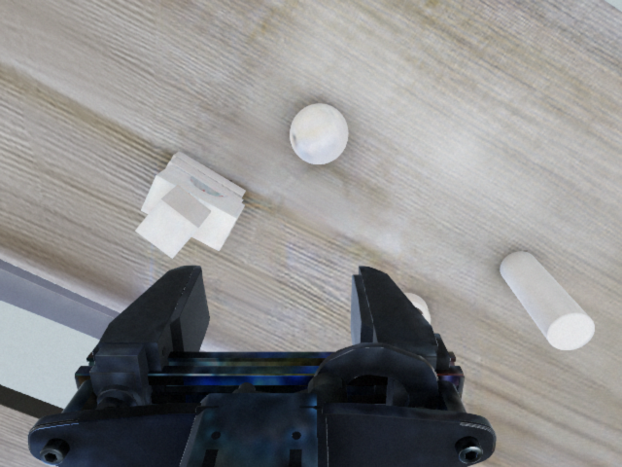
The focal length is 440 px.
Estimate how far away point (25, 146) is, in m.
0.353
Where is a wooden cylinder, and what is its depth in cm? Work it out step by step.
Pixel: (556, 327)
Endpoints: (529, 315), (561, 286)
Span in pixels = √((561 - 529)² + (315 - 286)²) = 43 px
Actual span ≈ 3.0 cm
Distance = focal length · actual span / span in pixels = 440 · 3.0 / 43 = 30.7 cm
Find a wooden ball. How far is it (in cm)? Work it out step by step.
Pixel: (321, 145)
Endpoints: (318, 103), (318, 164)
Span in pixels = 164 - 103 = 61 px
Actual span ≈ 4.2 cm
Distance = focal length · actual span / span in pixels = 440 · 4.2 / 61 = 30.3 cm
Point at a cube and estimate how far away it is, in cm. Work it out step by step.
Pixel: (165, 221)
Endpoints: (154, 245), (193, 196)
Span in pixels = √((193 - 154)² + (245 - 196)²) = 63 px
Actual span ≈ 4.1 cm
Distance = focal length · actual span / span in pixels = 440 · 4.1 / 63 = 28.6 cm
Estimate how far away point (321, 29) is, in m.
0.307
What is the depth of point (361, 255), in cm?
37.5
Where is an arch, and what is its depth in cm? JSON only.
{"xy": [220, 206], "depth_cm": 30.4}
